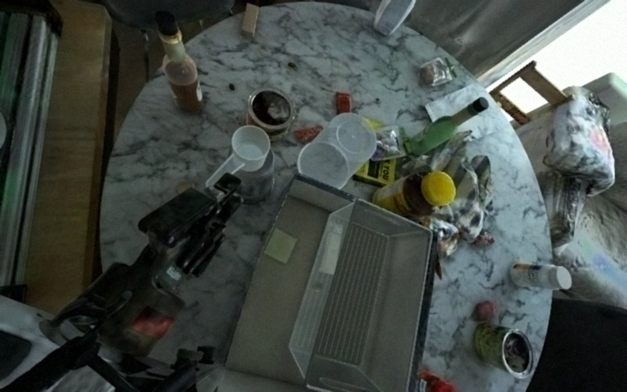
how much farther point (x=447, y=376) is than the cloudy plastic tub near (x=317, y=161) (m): 0.068
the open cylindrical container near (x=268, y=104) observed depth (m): 0.488
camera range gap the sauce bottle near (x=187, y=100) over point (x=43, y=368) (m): 0.332
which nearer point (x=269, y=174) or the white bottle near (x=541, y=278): point (x=269, y=174)
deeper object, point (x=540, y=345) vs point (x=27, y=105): point (x=540, y=345)
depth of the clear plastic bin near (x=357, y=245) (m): 0.491
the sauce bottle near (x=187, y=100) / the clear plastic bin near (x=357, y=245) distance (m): 0.408
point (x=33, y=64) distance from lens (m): 0.390
